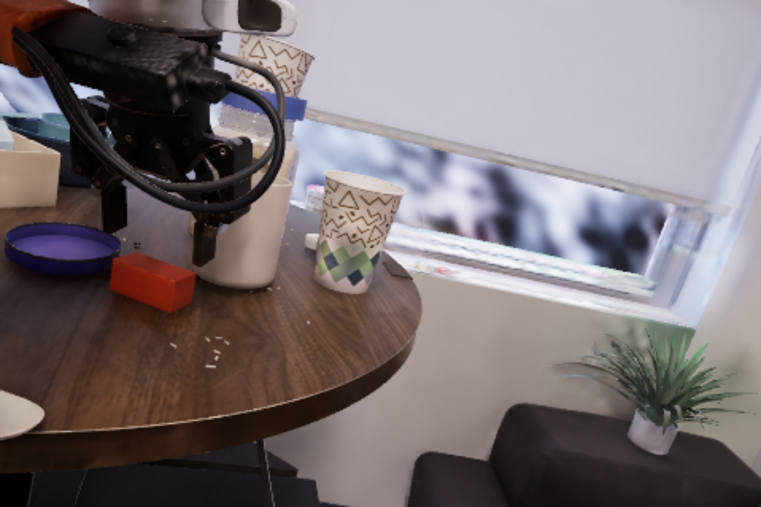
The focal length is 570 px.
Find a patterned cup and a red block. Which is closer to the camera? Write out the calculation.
Patterned cup: at (364, 205), depth ≈ 55.6 cm
Red block: at (146, 275), depth ≈ 45.1 cm
Comparison: 45.1 < 55.6
Closer: red block
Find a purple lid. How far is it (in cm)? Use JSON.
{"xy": [24, 242], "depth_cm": 51.3}
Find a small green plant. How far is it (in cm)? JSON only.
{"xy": [656, 439], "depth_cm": 137.5}
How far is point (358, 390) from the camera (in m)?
0.43
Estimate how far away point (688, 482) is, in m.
1.32
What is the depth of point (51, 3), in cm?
32.1
